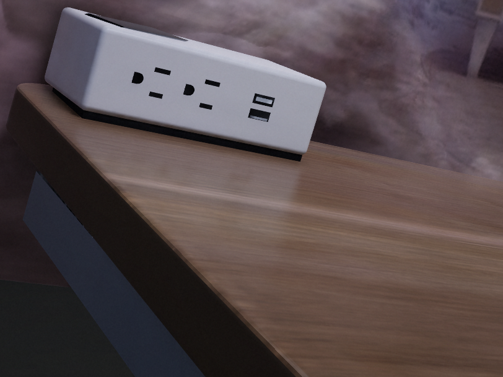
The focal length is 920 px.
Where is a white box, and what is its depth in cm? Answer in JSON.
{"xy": [112, 78], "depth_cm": 46.1}
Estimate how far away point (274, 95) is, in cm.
50.8
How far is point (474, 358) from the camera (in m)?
0.29
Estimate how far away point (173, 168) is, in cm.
41.5
